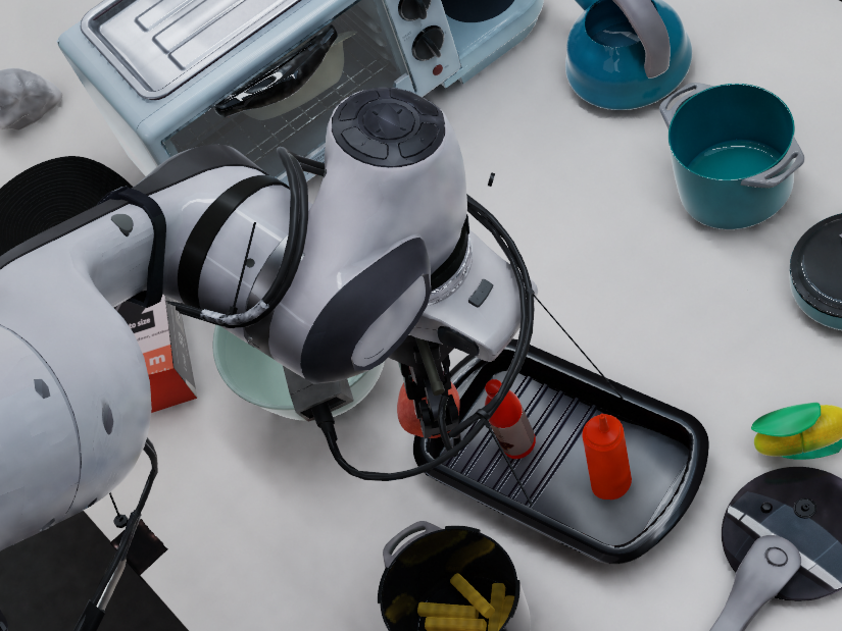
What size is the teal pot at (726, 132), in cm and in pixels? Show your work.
Real span ≈ 13.4 cm
Edge pixels: (721, 84), (752, 226)
Apparent span = √((752 - 721)² + (226 - 84)²) = 145 px
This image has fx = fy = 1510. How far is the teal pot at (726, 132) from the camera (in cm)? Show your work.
Depth = focal length × real span / apparent span = 1510 × 13.4 / 145 = 139.5 cm
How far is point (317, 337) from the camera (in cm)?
88.8
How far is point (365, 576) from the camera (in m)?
1.318
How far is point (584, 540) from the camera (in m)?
1.252
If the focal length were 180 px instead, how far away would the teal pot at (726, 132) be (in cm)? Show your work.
Depth = focal length × real span / apparent span = 180 × 13.4 / 145 = 16.6 cm
